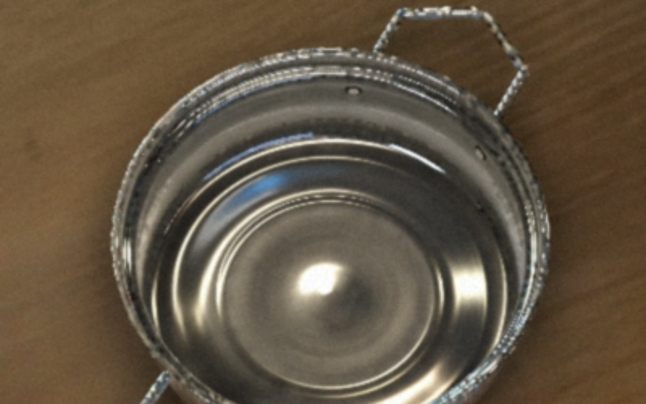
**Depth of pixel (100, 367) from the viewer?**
The image puts pixel (100, 367) at a depth of 94.5 centimetres.

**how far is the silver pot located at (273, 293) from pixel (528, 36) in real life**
From pixel (528, 36) to the silver pot located at (273, 293) it is 9.4 centimetres.

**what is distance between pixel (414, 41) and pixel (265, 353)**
A string stretched from pixel (414, 41) to pixel (265, 353) would measure 9.2 centimetres.

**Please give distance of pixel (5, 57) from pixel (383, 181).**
The Euclidean distance from pixel (5, 57) to pixel (383, 181) measures 9.8 centimetres.

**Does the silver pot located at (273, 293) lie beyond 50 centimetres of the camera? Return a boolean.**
true

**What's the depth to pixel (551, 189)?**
Pixel (551, 189) lies at roughly 96.8 centimetres from the camera.

